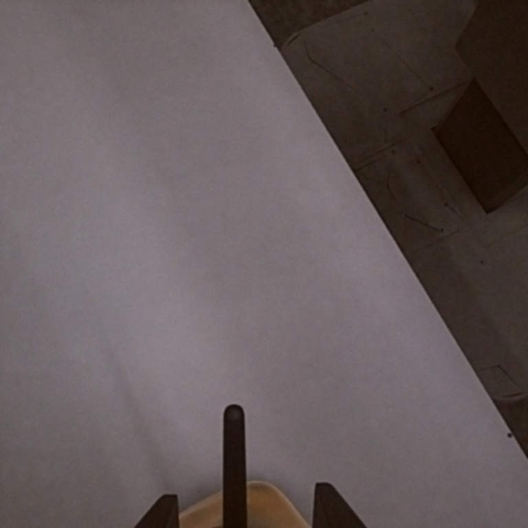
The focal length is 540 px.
The forward offset of the point at 98,20 from the gripper's fingertips along the gripper's pointing direction is 19.7 centimetres.
The in-plane displacement between the gripper axis and the point at 98,20 amounts to 7.3 centimetres to the left and 10.5 centimetres up.
Measured along the approach axis, the fingertips are short of the point at 349,496 by 8.0 centimetres.
Along where the gripper points, the separation between its tips and the point at 31,342 is 11.2 centimetres.
The lateral correction needed for the point at 349,496 is to the right.
